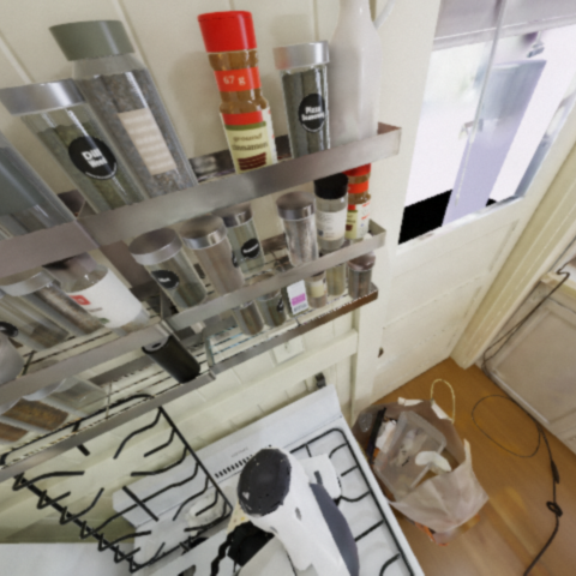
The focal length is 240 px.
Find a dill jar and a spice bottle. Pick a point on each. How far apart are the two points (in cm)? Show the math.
Dill jar: at (97, 177), depth ≈ 18.7 cm
Spice bottle: at (142, 106), depth ≈ 17.3 cm
Offset across the image ≈ 6.2 cm
Depth offset = 18.7 − 17.3 = 1.4 cm
Straight-line distance = √(offset across the image² + depth offset²) = √(6.2² + 1.4²) = 6.4 cm
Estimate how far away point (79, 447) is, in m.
0.398
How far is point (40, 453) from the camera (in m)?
0.306
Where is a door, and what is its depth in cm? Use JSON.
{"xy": [443, 283], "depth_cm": 102.4}
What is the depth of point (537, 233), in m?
1.002
